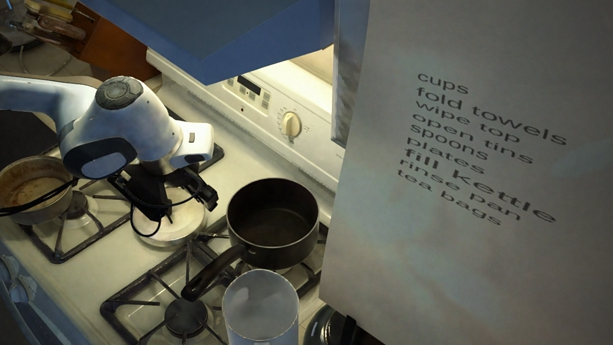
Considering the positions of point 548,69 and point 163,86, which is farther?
point 163,86

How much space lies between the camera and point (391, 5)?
0.702 m

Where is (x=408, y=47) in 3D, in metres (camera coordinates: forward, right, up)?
(0.716, 0.109, 0.134)

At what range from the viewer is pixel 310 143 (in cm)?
135.6

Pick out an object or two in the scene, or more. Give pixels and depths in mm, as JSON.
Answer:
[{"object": "knife", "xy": [54, 42], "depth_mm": 1538}, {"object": "burner grate", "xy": [154, 272], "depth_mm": 1322}, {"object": "black saucepan", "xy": [259, 239], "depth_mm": 1375}]

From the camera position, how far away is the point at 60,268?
1.356 meters

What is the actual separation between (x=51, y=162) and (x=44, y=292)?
30.1cm

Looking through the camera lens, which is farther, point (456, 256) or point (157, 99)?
point (157, 99)

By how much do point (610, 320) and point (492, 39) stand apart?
33.2 centimetres

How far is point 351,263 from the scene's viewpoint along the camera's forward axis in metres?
0.986

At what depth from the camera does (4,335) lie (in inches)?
89.57

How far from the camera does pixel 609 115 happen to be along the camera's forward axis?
0.590 meters

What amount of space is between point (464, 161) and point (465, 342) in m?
0.292

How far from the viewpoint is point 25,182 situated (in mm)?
1477

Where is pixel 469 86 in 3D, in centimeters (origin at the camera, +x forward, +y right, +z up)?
(68.5, 16.7, 8.9)

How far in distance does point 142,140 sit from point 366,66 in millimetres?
418

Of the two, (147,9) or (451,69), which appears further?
(147,9)

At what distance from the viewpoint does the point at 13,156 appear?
1557 millimetres
